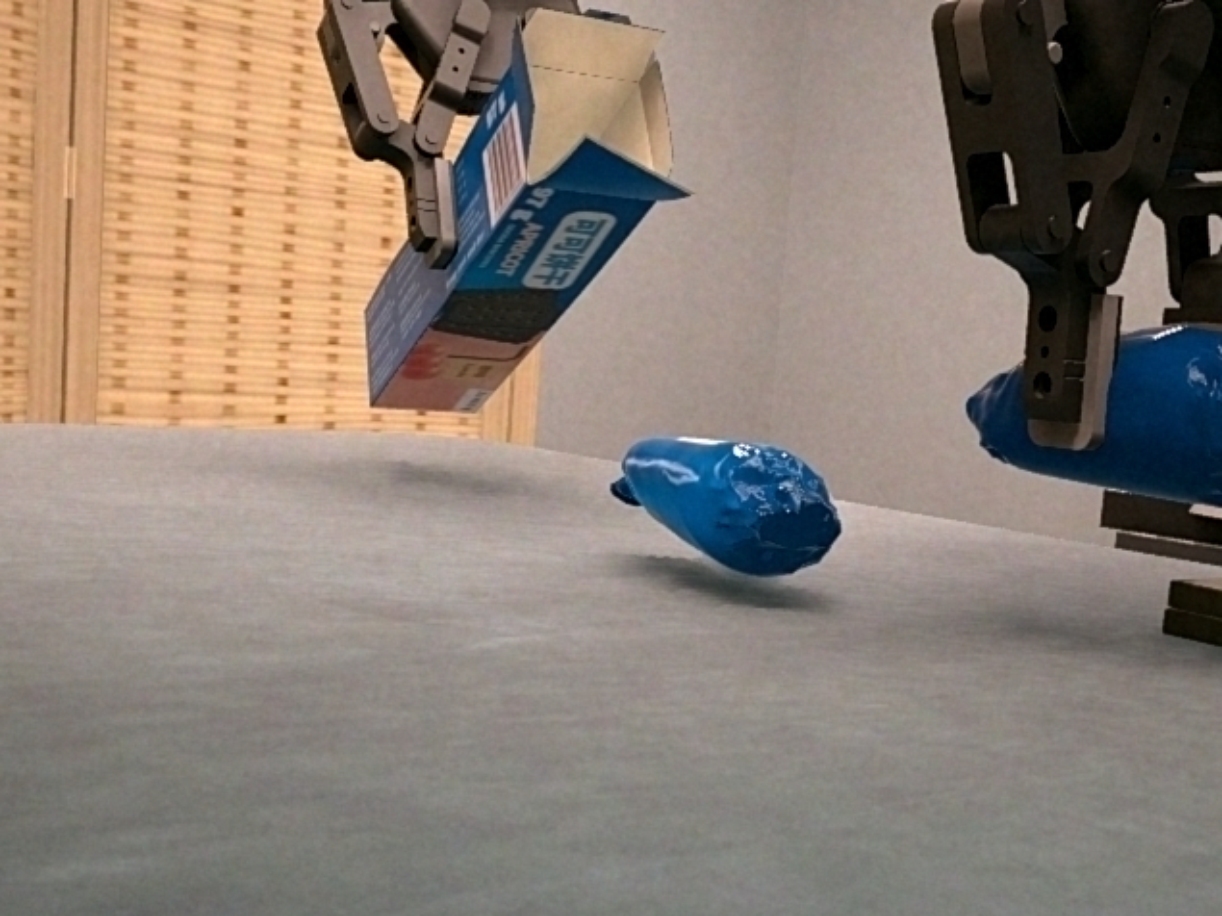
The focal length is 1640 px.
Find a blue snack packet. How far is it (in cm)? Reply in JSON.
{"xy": [1176, 430], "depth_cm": 37.7}
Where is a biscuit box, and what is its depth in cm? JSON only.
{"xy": [574, 193], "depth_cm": 56.4}
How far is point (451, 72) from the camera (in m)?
0.627
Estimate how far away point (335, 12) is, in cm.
61.7
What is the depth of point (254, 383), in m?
1.628
